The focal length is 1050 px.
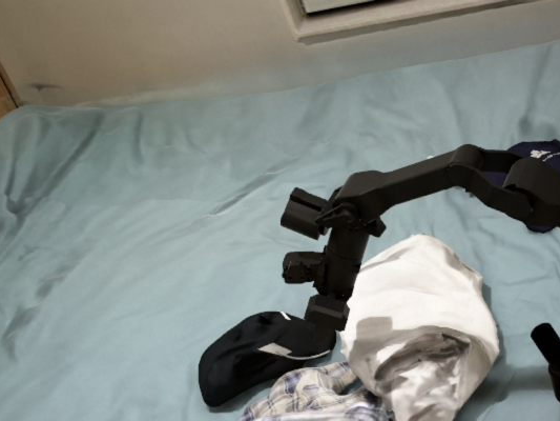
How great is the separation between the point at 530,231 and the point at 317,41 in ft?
4.899

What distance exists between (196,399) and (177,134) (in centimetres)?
111.0

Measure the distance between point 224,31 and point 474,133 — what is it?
1.305 metres

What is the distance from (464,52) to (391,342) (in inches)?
63.98

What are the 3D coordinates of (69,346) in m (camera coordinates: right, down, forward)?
(-0.421, 0.272, 2.108)

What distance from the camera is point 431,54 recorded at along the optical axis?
10.173 ft

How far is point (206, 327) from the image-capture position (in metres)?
2.012

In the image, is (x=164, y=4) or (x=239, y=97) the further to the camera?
(x=164, y=4)

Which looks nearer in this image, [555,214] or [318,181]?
[555,214]

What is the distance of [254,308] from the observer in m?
2.005

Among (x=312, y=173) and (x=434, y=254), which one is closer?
(x=434, y=254)

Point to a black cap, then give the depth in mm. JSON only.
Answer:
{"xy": [271, 341], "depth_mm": 1784}

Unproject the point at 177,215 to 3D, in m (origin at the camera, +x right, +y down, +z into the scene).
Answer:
(-0.240, 0.011, 2.451)

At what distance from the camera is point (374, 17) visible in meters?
3.087

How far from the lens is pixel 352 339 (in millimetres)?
1714

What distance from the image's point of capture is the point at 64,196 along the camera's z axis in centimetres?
266.5

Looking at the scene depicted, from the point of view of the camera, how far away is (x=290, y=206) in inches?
61.24

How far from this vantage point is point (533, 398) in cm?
154.3
